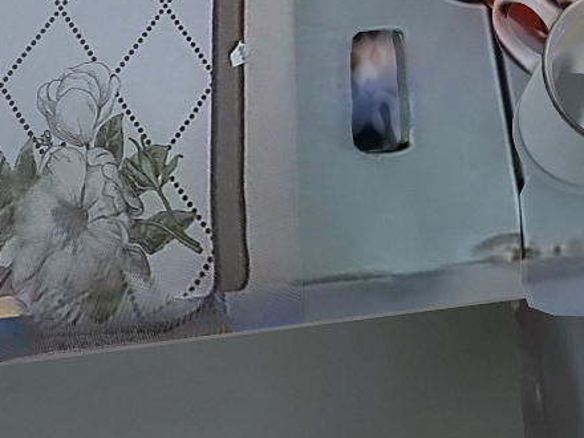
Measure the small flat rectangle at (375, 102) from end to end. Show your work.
Physical size ≈ 8.2 cm
Edges: (373, 30), (377, 151)
Size in pixels = √((377 − 373)² + (151 − 30)²) = 121 px
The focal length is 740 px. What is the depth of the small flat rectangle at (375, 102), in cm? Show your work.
Distance from the camera = focal length × physical size ÷ size in pixels = 740 × 8.2 ÷ 121 = 50.1 cm
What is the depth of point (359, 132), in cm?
46.8
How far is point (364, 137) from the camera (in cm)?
46.7
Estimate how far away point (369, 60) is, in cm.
48.1
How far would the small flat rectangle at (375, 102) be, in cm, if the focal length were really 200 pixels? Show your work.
Distance from the camera = focal length × physical size ÷ size in pixels = 200 × 8.2 ÷ 121 = 13.6 cm
